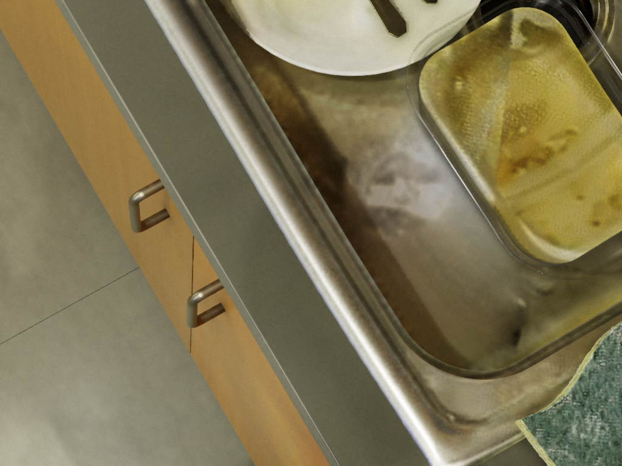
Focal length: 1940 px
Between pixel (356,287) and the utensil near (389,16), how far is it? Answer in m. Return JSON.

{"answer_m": 0.25}

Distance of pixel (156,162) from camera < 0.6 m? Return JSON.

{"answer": false}

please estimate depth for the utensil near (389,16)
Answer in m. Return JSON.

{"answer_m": 1.41}

